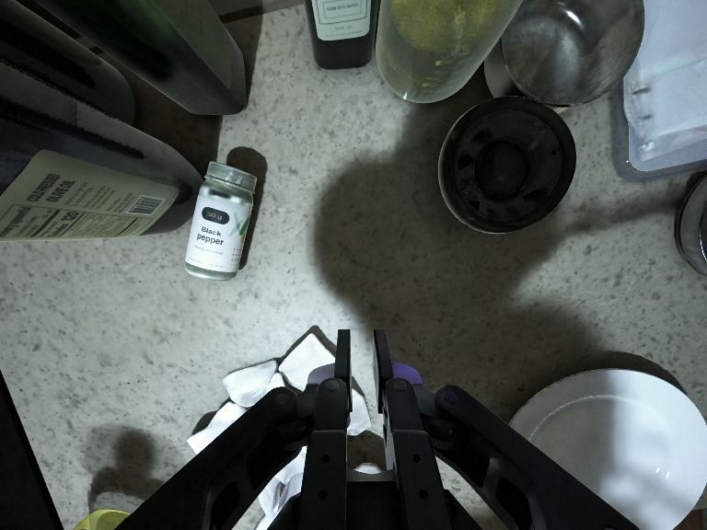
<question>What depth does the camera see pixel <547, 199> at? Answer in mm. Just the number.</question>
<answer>207</answer>
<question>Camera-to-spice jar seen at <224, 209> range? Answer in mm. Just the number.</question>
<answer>223</answer>
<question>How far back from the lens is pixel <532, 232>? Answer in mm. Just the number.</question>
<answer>265</answer>
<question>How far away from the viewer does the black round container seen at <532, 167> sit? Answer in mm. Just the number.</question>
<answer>207</answer>
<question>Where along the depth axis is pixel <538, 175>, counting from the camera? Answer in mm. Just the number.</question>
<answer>205</answer>
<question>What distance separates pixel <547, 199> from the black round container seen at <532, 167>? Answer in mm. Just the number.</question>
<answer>27</answer>
